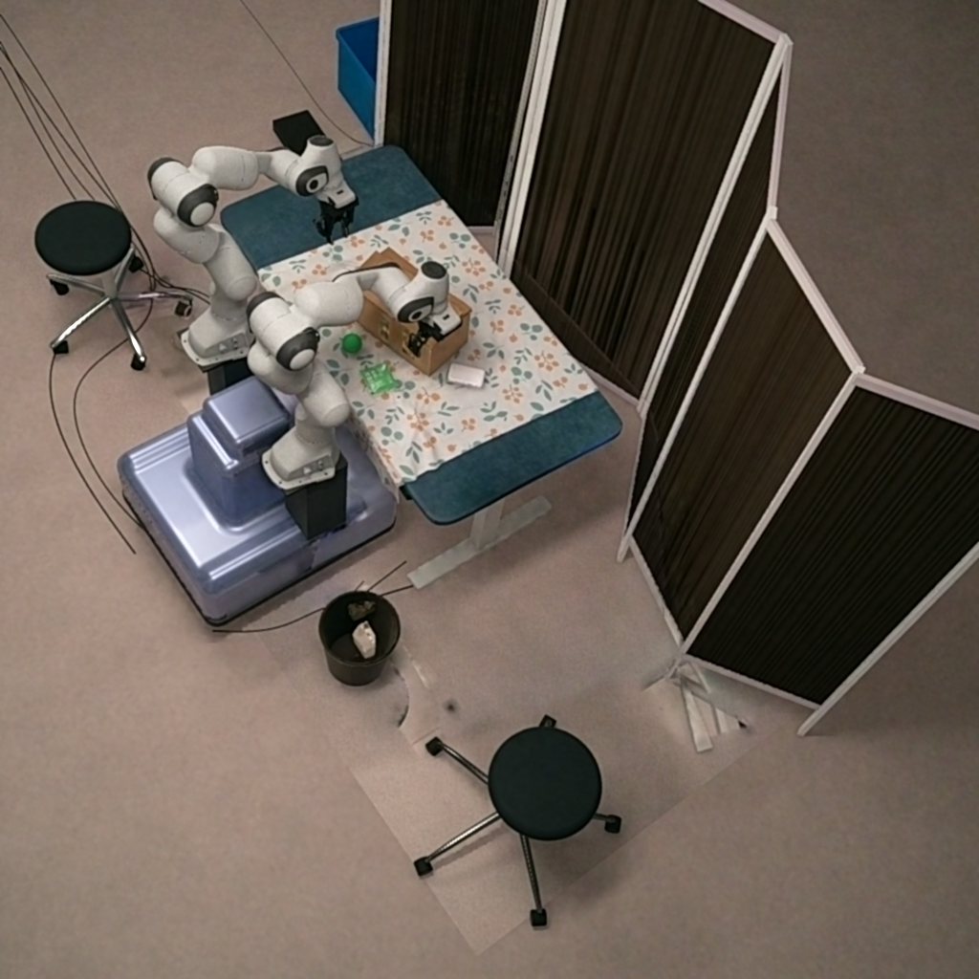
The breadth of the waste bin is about 0.25 metres.
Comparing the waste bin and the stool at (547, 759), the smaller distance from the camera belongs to the stool.
